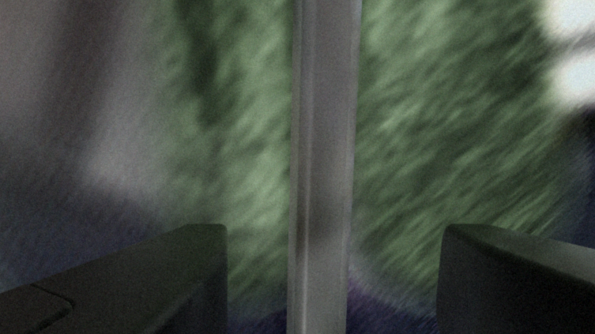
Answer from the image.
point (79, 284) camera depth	0.069 meters.
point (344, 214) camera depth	0.114 meters.
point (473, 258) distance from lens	0.092 meters.
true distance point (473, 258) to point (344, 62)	0.026 meters.
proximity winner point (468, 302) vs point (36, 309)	Point (36, 309).
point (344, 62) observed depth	0.107 meters.
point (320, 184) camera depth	0.112 meters.
